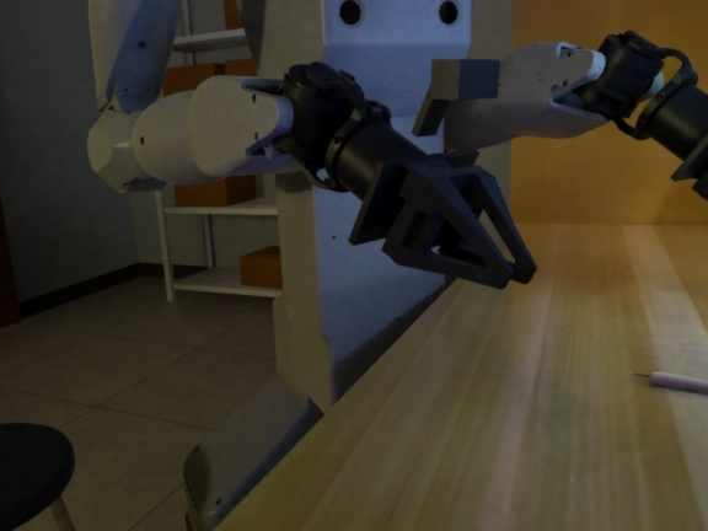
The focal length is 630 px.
Distance from camera to pixel (564, 240): does it exceed 130 cm? Reply YES or NO. -> NO
Depth to pixel (591, 156), please. [centimetres] Round it. Number only. -> 104
please estimate depth for pixel (535, 420)
[centimetres] Round it. Number only. -> 41
Of pixel (218, 438) and pixel (112, 177), which one is farther from the camera? -> pixel (218, 438)
Please compare pixel (564, 269) and pixel (251, 143) and say which is nearer to the camera. -> pixel (251, 143)
